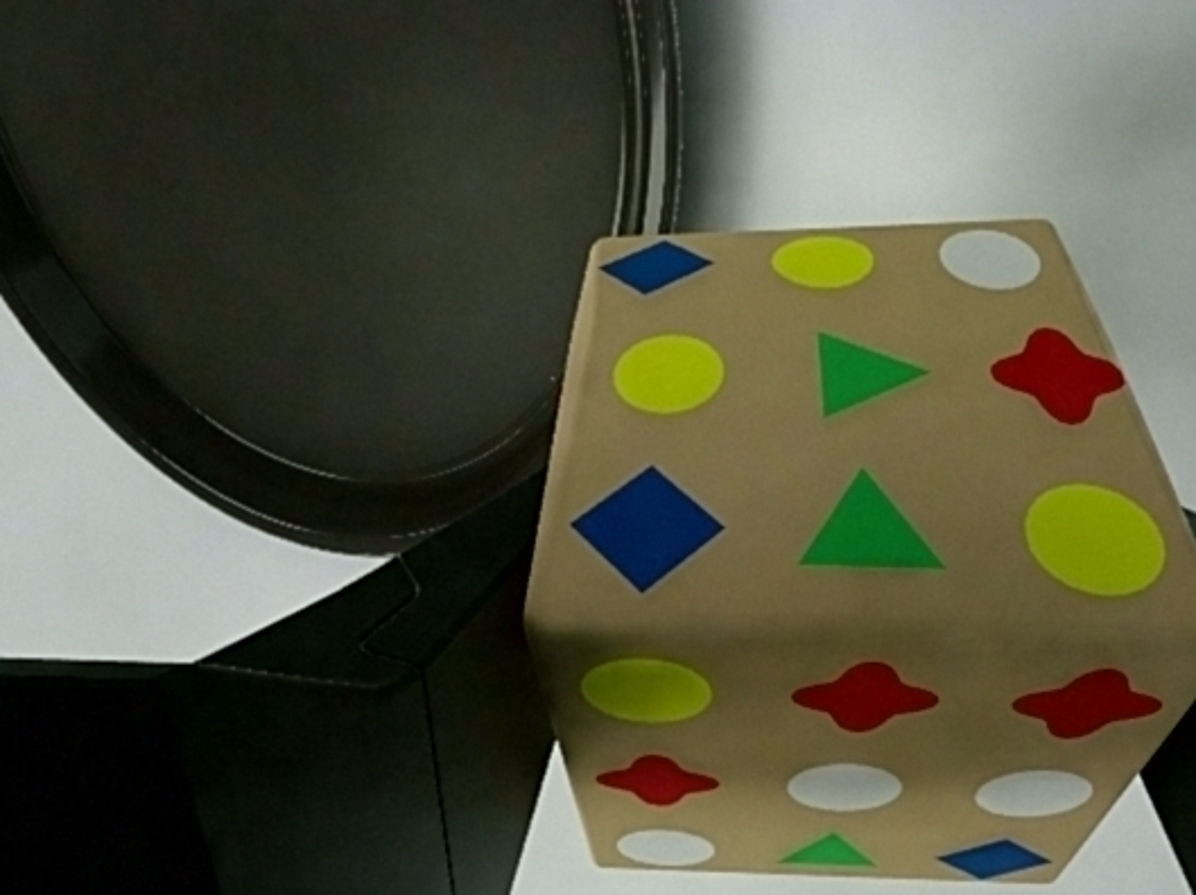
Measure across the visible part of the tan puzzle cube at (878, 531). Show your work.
Real span ≈ 7.5 cm
Edge pixels: (878, 226), (878, 879)
Span in the image = 879 − 226 = 653 px
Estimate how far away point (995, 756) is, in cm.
8.2
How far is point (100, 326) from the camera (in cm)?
30.0
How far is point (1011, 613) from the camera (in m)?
0.069
